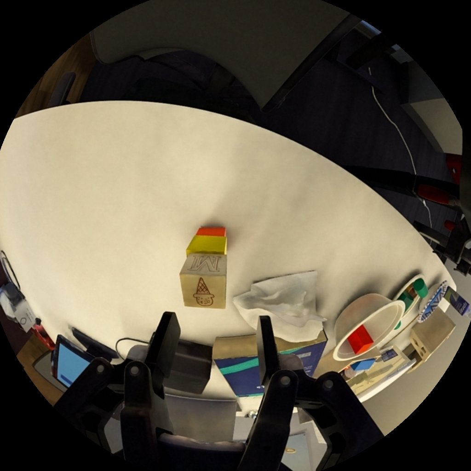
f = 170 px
Does the wooden block @ [198, 290] stretch wider than 1.7 centimetres? (Y/N)
Y

